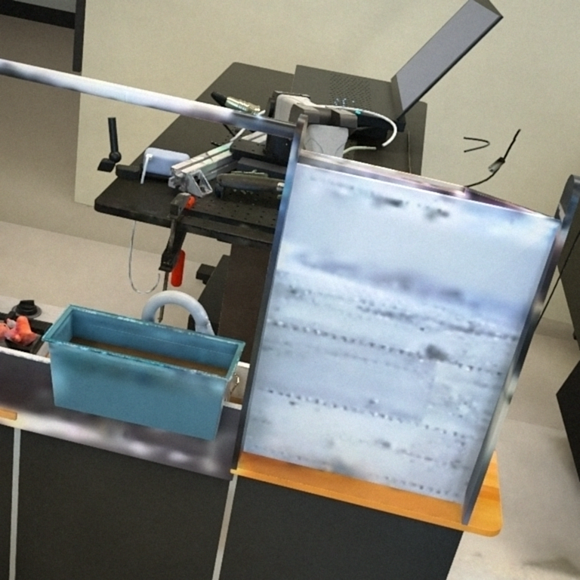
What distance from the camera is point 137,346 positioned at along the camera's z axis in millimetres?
1258

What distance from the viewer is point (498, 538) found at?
2.079 metres

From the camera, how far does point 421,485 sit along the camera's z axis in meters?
1.277

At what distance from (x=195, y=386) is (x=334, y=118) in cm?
54.3

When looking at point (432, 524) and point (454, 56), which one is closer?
point (432, 524)

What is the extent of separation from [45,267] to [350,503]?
1813mm

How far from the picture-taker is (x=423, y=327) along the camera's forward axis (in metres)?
1.154

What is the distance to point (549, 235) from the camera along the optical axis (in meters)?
1.066

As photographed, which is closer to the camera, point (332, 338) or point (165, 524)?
point (332, 338)

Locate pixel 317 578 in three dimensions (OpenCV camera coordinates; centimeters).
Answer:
(4.3, 45.0, 136.1)

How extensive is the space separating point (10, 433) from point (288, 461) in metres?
0.425

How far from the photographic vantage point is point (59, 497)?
137.0 centimetres

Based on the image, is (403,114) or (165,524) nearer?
(165,524)

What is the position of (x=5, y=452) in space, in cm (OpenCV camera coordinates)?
(-43.8, 25.1, 134.5)

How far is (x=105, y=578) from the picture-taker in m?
1.437

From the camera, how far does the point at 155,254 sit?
119.20 inches

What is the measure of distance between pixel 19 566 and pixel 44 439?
0.925ft
